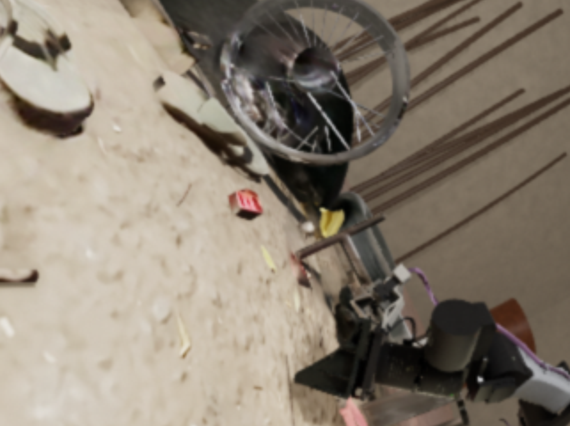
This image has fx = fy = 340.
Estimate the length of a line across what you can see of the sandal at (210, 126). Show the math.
Real size ≈ 6.4 cm
Edge pixels: (200, 139), (225, 110)
Apparent size = √((225 - 200)² + (139 - 110)²) = 38 px
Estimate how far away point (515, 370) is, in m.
0.30
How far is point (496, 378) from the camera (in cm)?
30.5
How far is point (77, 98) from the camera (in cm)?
28.7
